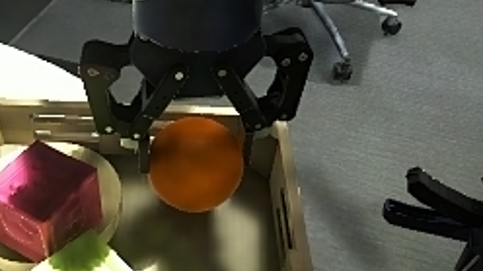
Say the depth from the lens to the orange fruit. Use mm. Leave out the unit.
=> 332
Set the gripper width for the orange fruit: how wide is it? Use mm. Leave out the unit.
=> 64
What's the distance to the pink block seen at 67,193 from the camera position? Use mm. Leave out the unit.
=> 309
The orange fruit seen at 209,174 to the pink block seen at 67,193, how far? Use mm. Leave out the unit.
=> 93
